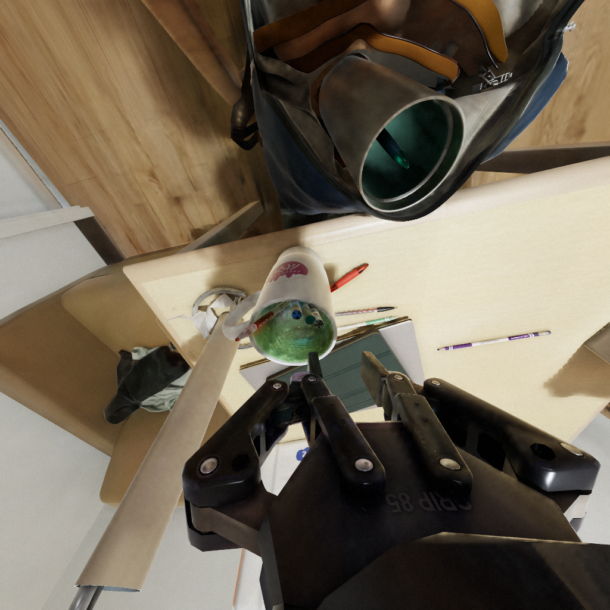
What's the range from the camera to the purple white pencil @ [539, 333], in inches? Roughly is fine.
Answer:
15
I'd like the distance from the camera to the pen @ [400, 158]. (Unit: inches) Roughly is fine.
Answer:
8
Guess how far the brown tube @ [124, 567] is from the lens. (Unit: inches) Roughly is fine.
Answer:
5
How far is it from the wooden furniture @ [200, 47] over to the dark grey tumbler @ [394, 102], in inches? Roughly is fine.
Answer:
11
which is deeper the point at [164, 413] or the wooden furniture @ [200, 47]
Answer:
point at [164, 413]
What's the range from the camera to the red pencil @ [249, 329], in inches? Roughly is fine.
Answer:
7
